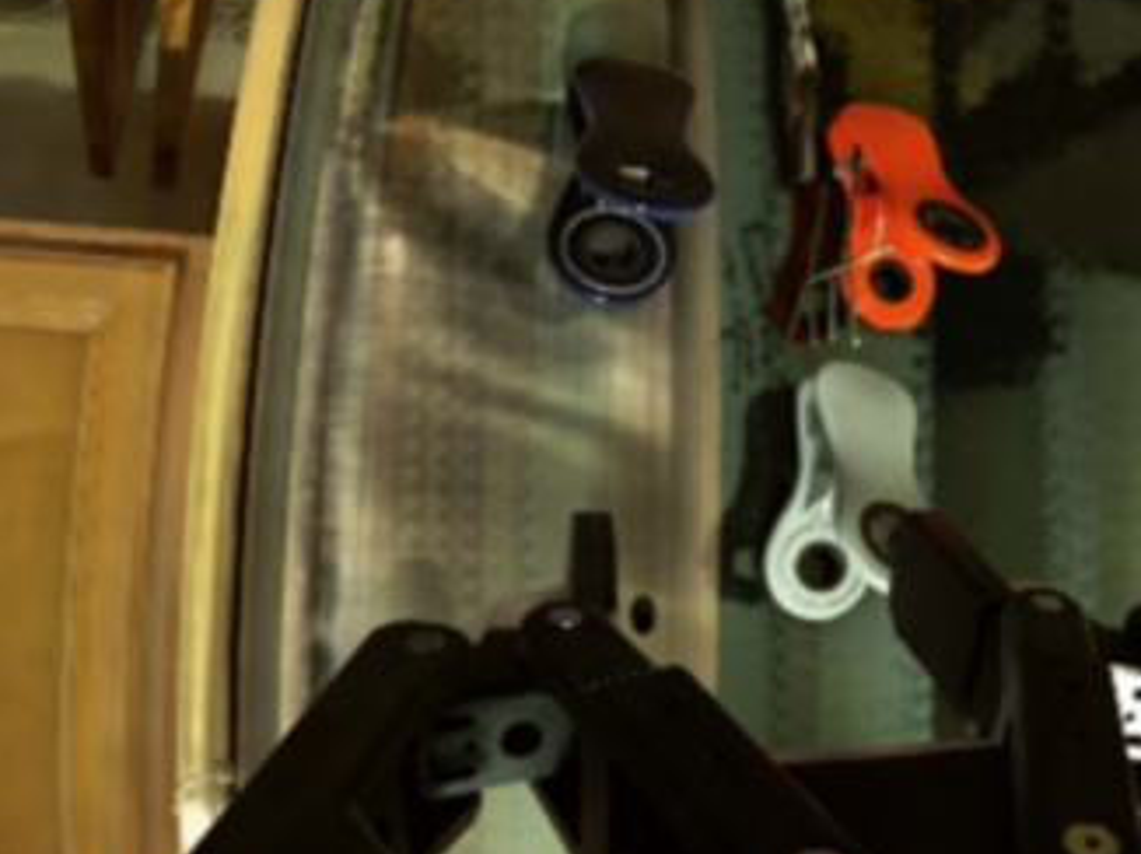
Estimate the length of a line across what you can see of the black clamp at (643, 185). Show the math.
Physical size ≈ 3.3 cm
Edges: (570, 175), (715, 195)
Size in the image = sqrt((715 - 570)^2 + (195 - 175)^2) = 146 px
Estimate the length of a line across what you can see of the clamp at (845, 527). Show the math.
Physical size ≈ 6.8 cm
Edges: (827, 619), (877, 371)
Size in the image = sqrt((877 - 827)^2 + (619 - 371)^2) = 253 px
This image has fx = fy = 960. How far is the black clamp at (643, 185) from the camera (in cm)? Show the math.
Distance from the camera = focal length * physical size / size in the image = 960 * 3.3 / 146 = 21.7 cm
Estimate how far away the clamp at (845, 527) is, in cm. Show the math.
Distance from the camera = focal length * physical size / size in the image = 960 * 6.8 / 253 = 25.8 cm
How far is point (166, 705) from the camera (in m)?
0.626
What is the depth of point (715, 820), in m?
0.079
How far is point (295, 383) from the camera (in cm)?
22.0
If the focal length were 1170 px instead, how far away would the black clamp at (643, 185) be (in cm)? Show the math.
Distance from the camera = focal length * physical size / size in the image = 1170 * 3.3 / 146 = 26.4 cm
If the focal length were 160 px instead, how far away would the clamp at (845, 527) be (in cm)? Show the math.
Distance from the camera = focal length * physical size / size in the image = 160 * 6.8 / 253 = 4.3 cm
